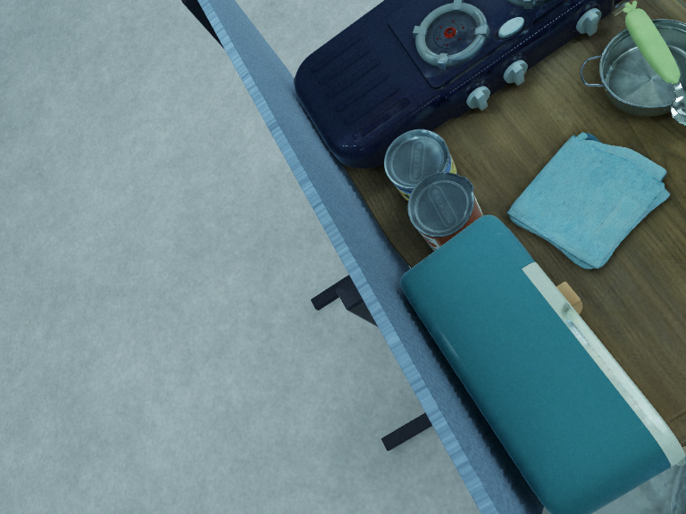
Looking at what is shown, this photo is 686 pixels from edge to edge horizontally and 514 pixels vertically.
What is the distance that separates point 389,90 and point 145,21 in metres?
1.595

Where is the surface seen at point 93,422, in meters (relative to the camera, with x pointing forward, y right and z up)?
(1.553, -0.682, -0.453)

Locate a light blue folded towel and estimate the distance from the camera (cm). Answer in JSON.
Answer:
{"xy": [561, 203], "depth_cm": 58.4}

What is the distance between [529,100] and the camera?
0.635 metres

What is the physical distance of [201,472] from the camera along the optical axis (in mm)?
1398

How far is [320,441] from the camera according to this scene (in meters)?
1.314

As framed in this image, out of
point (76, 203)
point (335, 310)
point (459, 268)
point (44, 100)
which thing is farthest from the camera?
point (44, 100)

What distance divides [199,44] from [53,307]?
0.936 m

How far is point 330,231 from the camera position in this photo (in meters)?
0.393

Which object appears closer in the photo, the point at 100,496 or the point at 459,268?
the point at 459,268

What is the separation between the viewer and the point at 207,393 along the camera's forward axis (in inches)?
57.17

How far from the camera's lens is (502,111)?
64.3cm

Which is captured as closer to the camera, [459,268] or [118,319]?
[459,268]

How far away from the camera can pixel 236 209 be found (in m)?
1.581

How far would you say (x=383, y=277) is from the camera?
0.458m

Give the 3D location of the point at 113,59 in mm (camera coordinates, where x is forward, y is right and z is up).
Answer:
(1937, -780, 674)

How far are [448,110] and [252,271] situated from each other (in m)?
0.955

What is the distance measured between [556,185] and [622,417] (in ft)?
0.926
